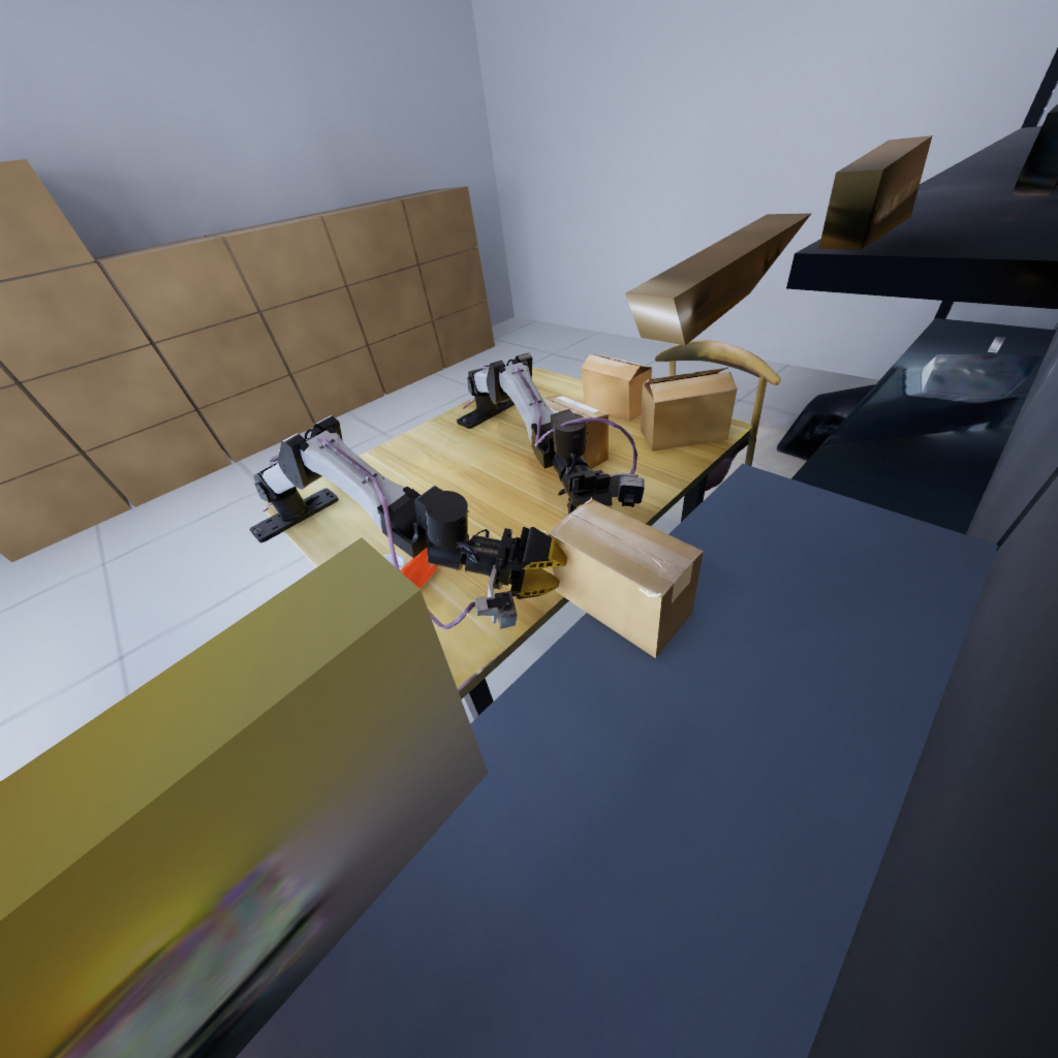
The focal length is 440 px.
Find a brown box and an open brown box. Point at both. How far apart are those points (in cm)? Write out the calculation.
Brown box: at (641, 590), depth ≈ 53.4 cm
Open brown box: at (691, 423), depth ≈ 103.9 cm
Offset in the image plane ≈ 41.2 cm
Depth offset = 103.9 - 53.4 = 50.5 cm
Straight-line distance = sqrt(offset in the image plane^2 + depth offset^2) = sqrt(41.2^2 + 50.5^2) = 65.2 cm
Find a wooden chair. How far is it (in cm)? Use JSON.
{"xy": [752, 362], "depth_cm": 148.0}
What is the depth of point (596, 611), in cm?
65.7
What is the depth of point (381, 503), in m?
0.661
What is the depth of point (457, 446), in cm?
121.8
